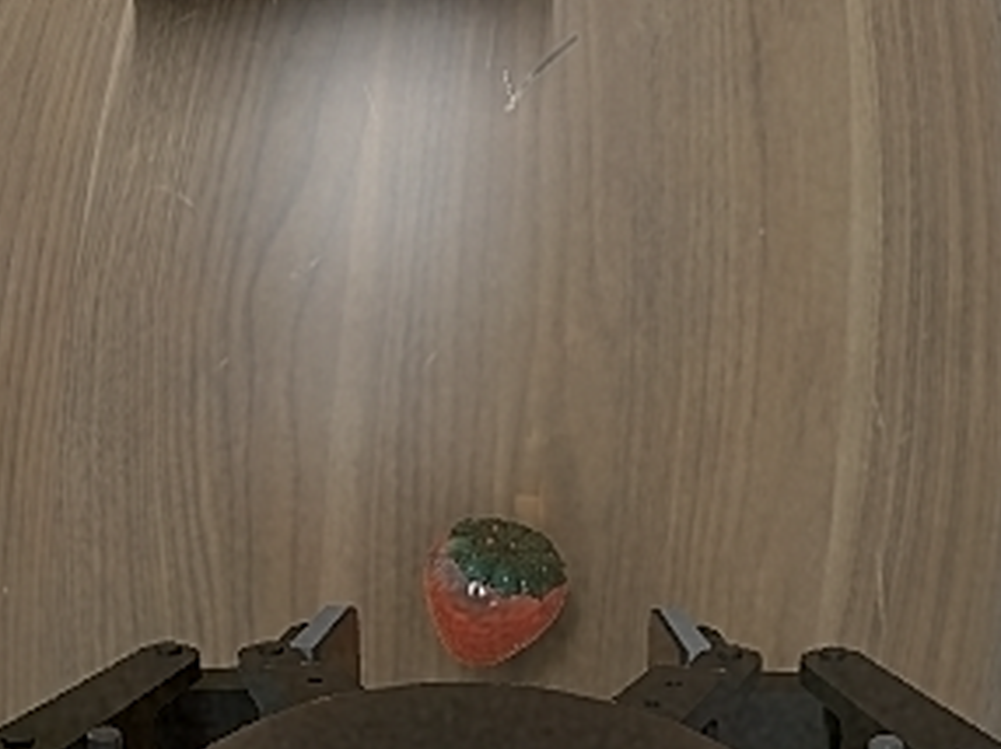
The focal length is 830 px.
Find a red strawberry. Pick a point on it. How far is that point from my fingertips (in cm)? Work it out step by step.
Where the fingertips would meet: at (503, 650), depth: about 18.1 cm
Red strawberry: at (495, 586), depth: about 22.5 cm
Ahead = object depth - fingertip depth = 22.5 - 18.1 = 4.4 cm
Right of the fingertips: about -0.3 cm
Down from the fingertips: about 0.0 cm
Distance = sqrt(ahead^2 + right^2 + down^2) = sqrt(4.4^2 + (-0.3)^2 + 0.0^2) = 4.4 cm
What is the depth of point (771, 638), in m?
0.27
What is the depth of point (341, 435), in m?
0.27
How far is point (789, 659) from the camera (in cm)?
26.5
